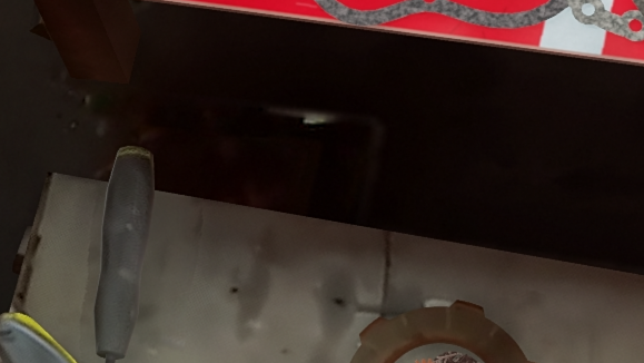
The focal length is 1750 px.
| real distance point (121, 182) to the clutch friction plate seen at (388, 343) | 15.2 centimetres |
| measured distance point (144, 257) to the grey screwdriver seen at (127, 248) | 1.2 centimetres |
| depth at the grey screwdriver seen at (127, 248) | 84.5 centimetres |
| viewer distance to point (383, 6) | 81.3 centimetres |
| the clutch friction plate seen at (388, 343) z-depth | 83.5 centimetres |
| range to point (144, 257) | 85.4 centimetres |
